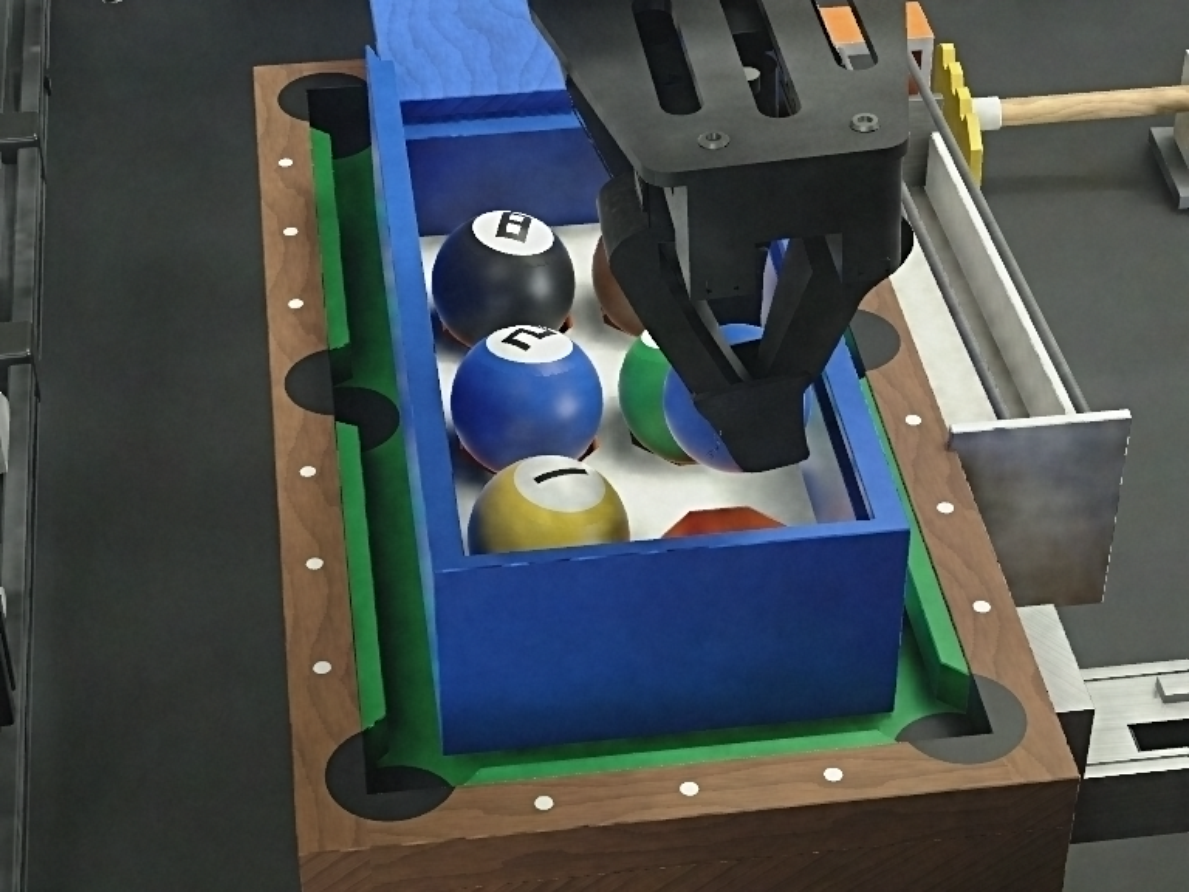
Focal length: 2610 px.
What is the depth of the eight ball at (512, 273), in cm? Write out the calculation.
Physical size ≈ 3.3 cm
Edges: (432, 290), (572, 261)
Size in the image = √((572 - 432)² + (290 - 261)²) = 143 px
Depth = focal length × physical size / size in the image = 2610 × 3.3 / 143 = 60.2 cm
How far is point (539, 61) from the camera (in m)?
0.646
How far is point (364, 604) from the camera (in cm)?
54.3
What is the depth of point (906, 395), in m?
0.596
